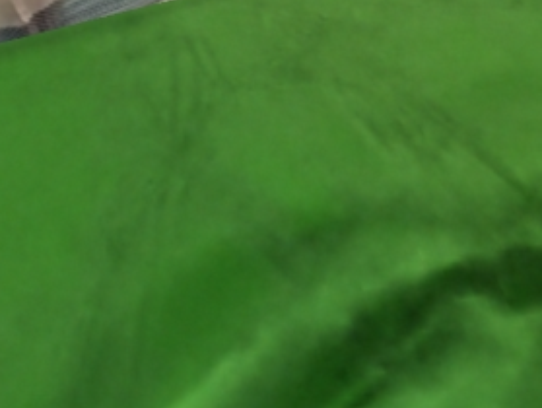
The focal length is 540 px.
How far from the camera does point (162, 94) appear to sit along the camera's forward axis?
0.618 feet

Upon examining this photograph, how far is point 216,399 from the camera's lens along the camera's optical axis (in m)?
0.131

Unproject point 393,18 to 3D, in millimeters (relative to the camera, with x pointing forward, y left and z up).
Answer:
(237, -53, 82)

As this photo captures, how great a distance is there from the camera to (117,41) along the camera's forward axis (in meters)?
0.203

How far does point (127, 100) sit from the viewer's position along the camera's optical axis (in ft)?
0.608

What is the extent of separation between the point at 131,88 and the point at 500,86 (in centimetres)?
14.2

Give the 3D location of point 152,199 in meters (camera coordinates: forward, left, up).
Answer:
(0.162, 0.036, 0.002)

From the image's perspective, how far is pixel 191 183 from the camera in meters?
0.166

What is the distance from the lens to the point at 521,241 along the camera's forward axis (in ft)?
0.553

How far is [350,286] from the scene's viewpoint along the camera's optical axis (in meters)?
0.151

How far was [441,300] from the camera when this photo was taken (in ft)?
0.498

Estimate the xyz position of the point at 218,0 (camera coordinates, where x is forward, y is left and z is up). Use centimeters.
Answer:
(22.6, 2.3, 8.8)

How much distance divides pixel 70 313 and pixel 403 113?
0.425 feet

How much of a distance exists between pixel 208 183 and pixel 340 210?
0.135 feet

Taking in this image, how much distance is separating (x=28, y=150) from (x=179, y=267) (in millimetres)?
66

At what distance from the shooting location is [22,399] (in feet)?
0.418
